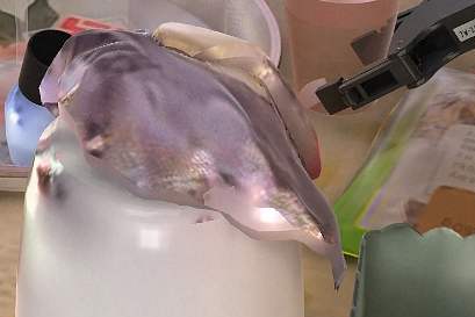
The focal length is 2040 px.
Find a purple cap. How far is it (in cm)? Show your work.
Pixel: (162, 114)
Edges: (49, 66), (325, 197)
Apparent size = √((325 - 49)² + (197 - 66)²) = 306 px
Physical size ≈ 14.9 cm
Distance = focal length × physical size / apparent size = 2040 × 14.9 / 306 = 99.3 cm
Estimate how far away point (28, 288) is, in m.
0.963
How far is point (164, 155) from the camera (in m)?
0.909
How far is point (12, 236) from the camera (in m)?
1.199
